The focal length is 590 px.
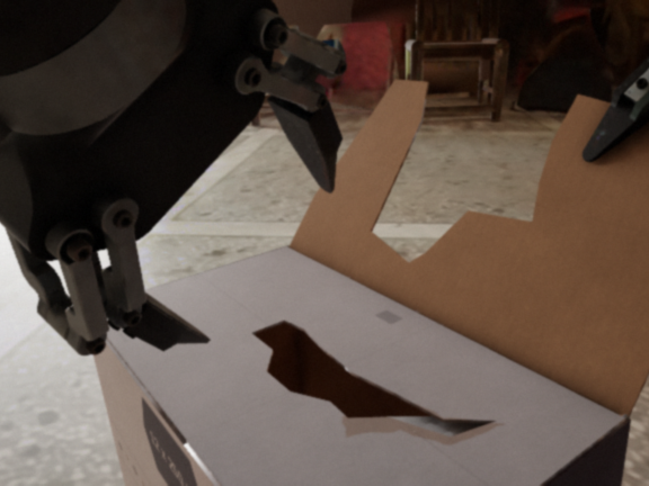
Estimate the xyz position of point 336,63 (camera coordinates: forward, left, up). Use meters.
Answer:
(0.193, -0.004, 0.058)

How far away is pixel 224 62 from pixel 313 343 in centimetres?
34.0

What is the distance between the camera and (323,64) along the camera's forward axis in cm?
18.8

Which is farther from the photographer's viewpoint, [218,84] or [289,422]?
[289,422]

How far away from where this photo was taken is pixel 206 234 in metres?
1.015

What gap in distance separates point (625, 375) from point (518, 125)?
6.406 feet

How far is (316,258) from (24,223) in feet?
0.988

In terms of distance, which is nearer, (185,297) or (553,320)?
(553,320)

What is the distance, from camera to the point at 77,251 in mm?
146

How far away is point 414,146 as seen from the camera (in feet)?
5.678

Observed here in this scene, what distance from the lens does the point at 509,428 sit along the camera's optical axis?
0.250m

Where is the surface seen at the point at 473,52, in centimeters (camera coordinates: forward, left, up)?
(186.2, -47.2, 60.3)

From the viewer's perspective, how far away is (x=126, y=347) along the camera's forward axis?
0.337 m

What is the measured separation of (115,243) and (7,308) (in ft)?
2.278

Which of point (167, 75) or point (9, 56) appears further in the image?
point (167, 75)

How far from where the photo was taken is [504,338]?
0.308 m

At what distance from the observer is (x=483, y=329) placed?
318 millimetres
